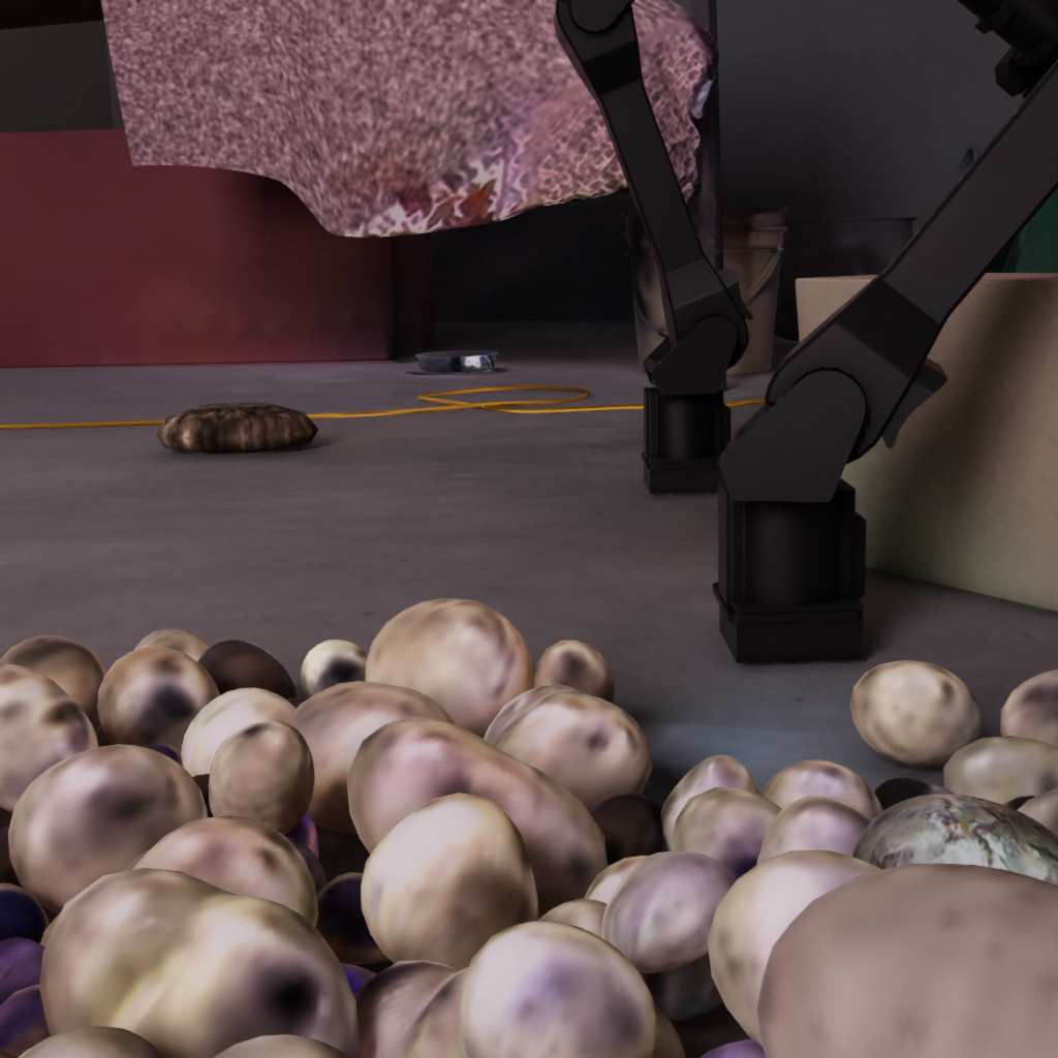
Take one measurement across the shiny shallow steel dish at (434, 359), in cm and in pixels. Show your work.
Actual span ≈ 12.5 cm
Opposite edges: (418, 361), (494, 361)
Apparent span = 494 - 418 = 76 px
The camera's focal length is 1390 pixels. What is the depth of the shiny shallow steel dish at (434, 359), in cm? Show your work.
Depth = focal length · actual span / apparent span = 1390 · 12.5 / 76 = 228.6 cm
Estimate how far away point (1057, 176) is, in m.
0.609
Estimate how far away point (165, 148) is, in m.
2.038
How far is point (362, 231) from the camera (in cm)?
193.6
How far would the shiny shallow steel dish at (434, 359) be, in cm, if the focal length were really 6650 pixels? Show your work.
Depth = focal length · actual span / apparent span = 6650 · 12.5 / 76 = 1093.8 cm
